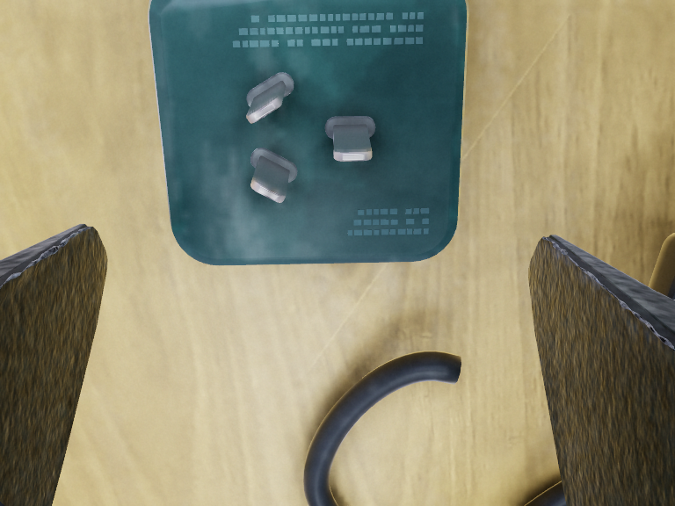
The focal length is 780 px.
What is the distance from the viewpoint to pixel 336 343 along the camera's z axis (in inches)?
8.89

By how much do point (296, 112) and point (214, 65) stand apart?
17mm

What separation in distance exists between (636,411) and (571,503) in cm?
3.3

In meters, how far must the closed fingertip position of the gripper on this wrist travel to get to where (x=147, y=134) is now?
0.078

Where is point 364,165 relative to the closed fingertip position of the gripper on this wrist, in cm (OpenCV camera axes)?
(0.9, -0.9, 0.4)

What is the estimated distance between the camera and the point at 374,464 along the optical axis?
243mm

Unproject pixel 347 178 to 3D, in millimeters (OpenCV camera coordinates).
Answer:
(2, -14, 147)

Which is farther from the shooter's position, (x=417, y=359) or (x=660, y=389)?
(x=417, y=359)

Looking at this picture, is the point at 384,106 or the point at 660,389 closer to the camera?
the point at 660,389

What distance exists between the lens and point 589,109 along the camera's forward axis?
20.0 cm

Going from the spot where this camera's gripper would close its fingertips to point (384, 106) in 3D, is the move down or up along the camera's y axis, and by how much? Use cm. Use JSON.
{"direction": "up", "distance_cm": 2.0}

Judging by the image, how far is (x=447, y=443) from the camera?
240 millimetres

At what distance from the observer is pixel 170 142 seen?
14.4cm

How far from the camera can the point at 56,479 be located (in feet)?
0.425

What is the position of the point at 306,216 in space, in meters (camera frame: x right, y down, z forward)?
(-0.006, -0.007, 0.150)

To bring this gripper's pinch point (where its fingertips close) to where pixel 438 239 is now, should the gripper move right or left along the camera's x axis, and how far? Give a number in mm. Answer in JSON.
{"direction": "right", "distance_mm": 24}

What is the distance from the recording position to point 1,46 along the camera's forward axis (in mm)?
192

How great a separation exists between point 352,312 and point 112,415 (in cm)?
7.9

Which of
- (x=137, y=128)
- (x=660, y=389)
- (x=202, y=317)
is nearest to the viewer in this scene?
(x=660, y=389)

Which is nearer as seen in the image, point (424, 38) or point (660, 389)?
point (660, 389)

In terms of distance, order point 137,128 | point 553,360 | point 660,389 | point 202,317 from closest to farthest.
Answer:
point 660,389
point 553,360
point 137,128
point 202,317

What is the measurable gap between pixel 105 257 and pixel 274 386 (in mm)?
93

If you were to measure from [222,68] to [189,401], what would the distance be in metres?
0.124

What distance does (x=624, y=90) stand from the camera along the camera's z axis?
0.651 feet

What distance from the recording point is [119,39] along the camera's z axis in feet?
0.629

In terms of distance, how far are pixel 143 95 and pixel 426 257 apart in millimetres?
89

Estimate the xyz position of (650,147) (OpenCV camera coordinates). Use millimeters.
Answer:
(82, -28, 204)
